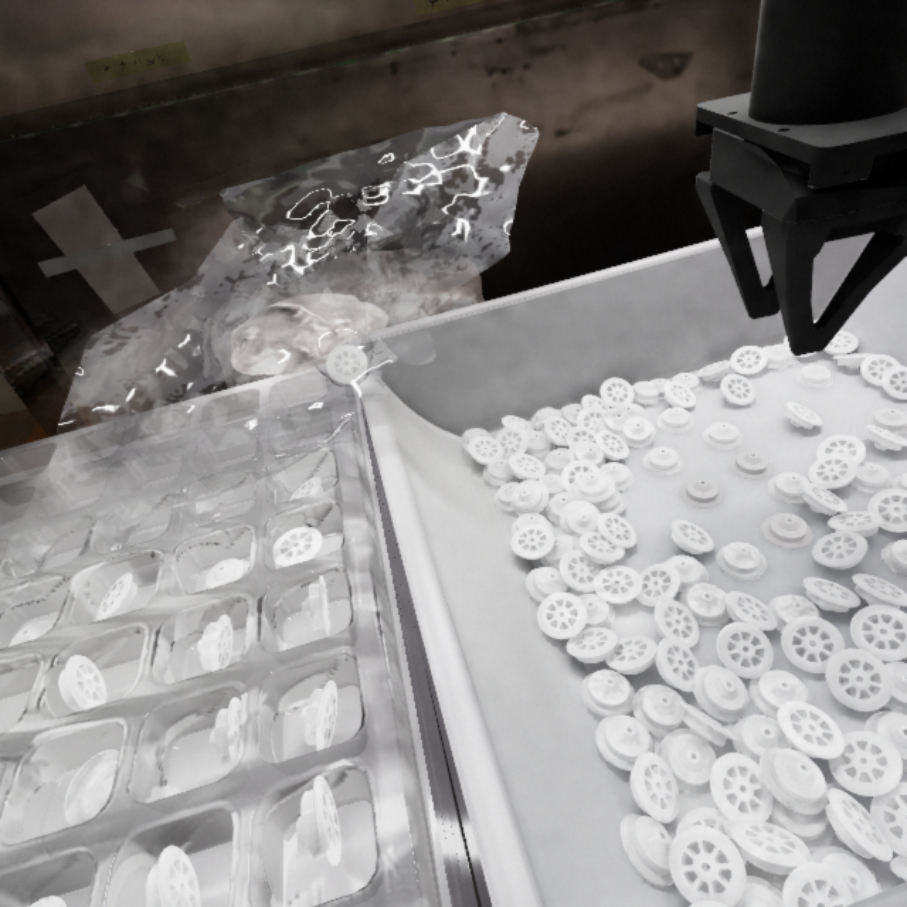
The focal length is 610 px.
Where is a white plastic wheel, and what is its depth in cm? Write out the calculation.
Location: (692, 496)
Edge pixels: (680, 493), (724, 493)
Size in the image = 724 - 680 = 44 px
True size ≈ 2.8 cm
Depth = focal length * true size / size in the image = 610 * 2.8 / 44 = 38.8 cm
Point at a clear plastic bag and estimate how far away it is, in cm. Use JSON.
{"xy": [322, 356], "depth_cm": 39.9}
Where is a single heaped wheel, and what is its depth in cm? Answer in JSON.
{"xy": [666, 587], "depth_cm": 35.0}
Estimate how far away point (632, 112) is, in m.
0.568
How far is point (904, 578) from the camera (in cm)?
34.2
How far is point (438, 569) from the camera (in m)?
0.296
